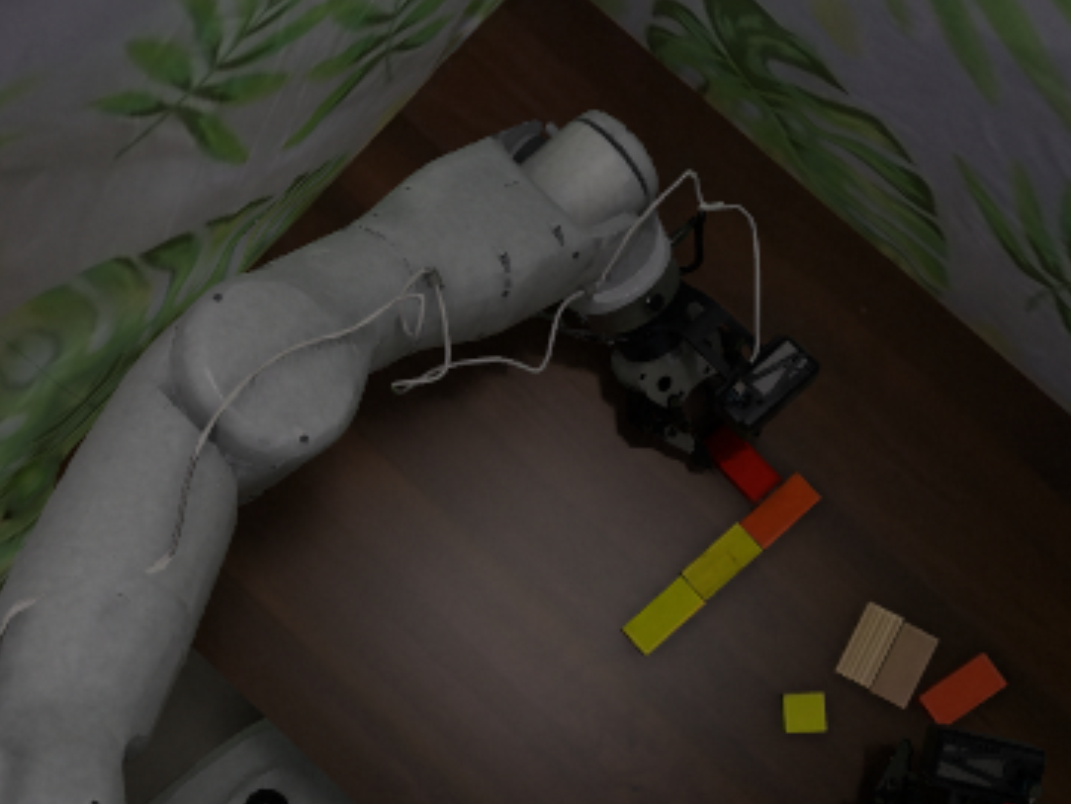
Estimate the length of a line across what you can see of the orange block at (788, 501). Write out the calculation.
Physical span ≈ 6.1 cm
Opposite edges: (751, 536), (809, 483)
Span in the image = √((809 - 751)² + (536 - 483)²) = 79 px
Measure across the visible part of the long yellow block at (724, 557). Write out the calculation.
Physical span ≈ 6.0 cm
Opposite edges: (691, 587), (750, 535)
Span in the image = √((750 - 691)² + (587 - 535)²) = 79 px
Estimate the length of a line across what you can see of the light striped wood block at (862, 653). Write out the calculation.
Physical span ≈ 6.1 cm
Opposite edges: (850, 679), (885, 608)
Span in the image = √((885 - 850)² + (679 - 608)²) = 79 px
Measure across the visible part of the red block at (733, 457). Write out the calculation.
Physical span ≈ 6.0 cm
Opposite edges: (712, 436), (768, 492)
Span in the image = √((768 - 712)² + (492 - 436)²) = 79 px
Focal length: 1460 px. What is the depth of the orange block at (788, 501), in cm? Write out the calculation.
Depth = focal length · physical span / span in the image = 1460 · 6.1 / 79 = 112.7 cm
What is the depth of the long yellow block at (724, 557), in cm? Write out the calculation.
Depth = focal length · physical span / span in the image = 1460 · 6.0 / 79 = 110.9 cm
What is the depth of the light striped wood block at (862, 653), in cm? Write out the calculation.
Depth = focal length · physical span / span in the image = 1460 · 6.1 / 79 = 112.7 cm
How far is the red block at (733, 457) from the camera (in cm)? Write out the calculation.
Depth = focal length · physical span / span in the image = 1460 · 6.0 / 79 = 110.9 cm
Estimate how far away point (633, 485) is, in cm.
114.2
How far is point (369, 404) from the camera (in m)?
1.16
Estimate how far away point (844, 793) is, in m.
1.11
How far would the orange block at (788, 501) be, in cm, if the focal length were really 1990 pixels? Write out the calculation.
Depth = focal length · physical span / span in the image = 1990 · 6.1 / 79 = 153.7 cm
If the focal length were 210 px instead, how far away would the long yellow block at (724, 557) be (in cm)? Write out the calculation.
Depth = focal length · physical span / span in the image = 210 · 6.0 / 79 = 15.9 cm
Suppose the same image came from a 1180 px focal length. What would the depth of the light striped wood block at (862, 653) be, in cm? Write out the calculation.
Depth = focal length · physical span / span in the image = 1180 · 6.1 / 79 = 91.1 cm
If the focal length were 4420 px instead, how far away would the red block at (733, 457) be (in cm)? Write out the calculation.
Depth = focal length · physical span / span in the image = 4420 · 6.0 / 79 = 335.7 cm
